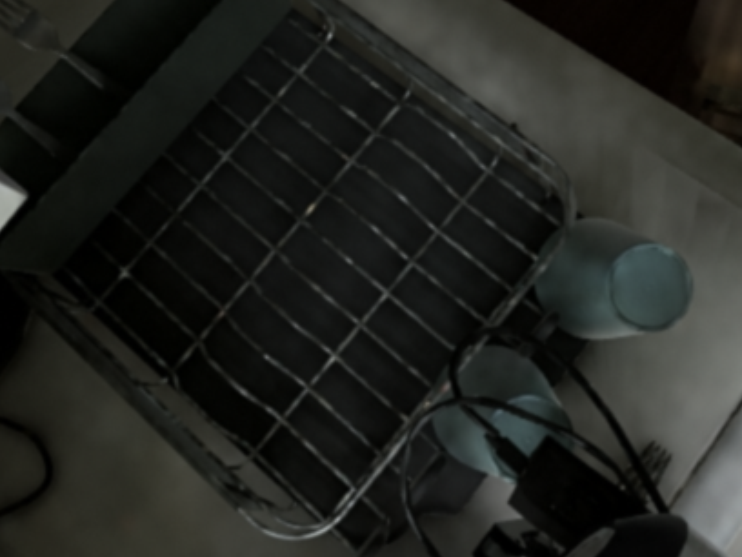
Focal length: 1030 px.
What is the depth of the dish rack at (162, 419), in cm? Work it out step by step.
Physical size ≈ 34.1 cm
Edge pixels: (163, 439), (470, 96)
Size in pixels = √((470 − 163)² + (439 − 96)²) = 460 px
Distance from the camera = focal length × physical size / size in pixels = 1030 × 34.1 / 460 = 76.4 cm
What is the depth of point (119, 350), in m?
0.850
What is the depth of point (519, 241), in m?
0.797
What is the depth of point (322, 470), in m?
0.769
